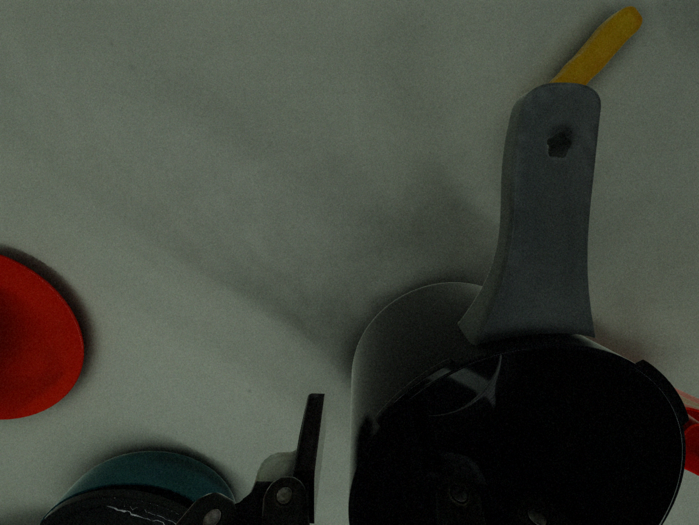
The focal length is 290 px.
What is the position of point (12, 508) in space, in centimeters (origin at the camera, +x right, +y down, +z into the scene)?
(-23.2, 16.9, 19.9)

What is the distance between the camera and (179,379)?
6.93 inches

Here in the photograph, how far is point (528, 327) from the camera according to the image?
0.294 feet

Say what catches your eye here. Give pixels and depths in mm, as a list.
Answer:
- yellow fry [590,63]: 127 mm

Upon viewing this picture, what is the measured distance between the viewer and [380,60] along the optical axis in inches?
5.29

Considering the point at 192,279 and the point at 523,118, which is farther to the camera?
the point at 192,279

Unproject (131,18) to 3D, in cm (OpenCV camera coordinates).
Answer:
(-9.6, -10.7, 12.7)

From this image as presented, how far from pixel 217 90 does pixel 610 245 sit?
22.3cm

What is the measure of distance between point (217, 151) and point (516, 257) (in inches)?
5.47

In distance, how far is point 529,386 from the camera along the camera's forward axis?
0.550ft

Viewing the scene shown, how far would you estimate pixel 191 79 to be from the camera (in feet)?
0.44

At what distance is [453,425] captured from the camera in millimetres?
185

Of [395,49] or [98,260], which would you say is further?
[98,260]

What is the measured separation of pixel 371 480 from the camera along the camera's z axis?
133 mm

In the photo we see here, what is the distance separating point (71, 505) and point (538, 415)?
26.0cm

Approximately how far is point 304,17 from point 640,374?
0.613ft

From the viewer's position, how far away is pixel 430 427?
0.11 m

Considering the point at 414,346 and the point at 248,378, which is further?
the point at 248,378
